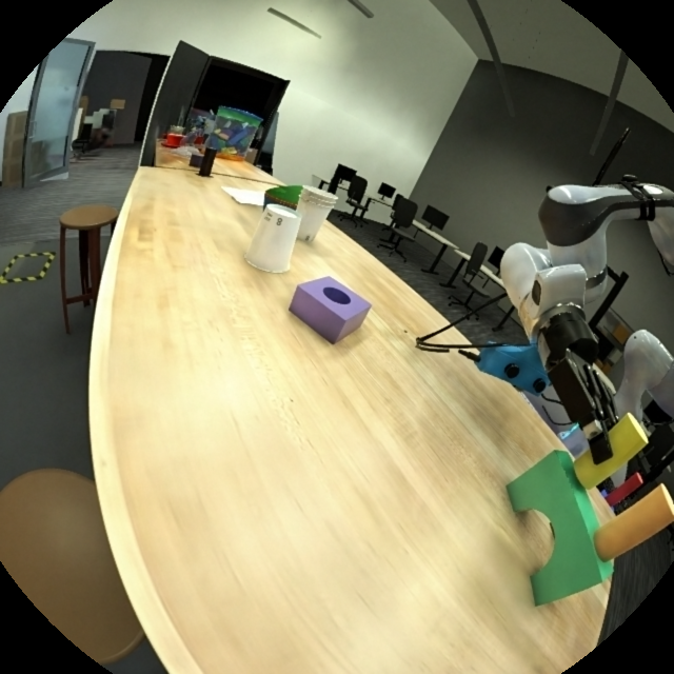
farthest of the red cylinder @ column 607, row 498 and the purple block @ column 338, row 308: The red cylinder
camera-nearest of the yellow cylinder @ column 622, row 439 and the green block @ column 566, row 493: The yellow cylinder
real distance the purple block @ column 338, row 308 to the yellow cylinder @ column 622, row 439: 33.4 centimetres
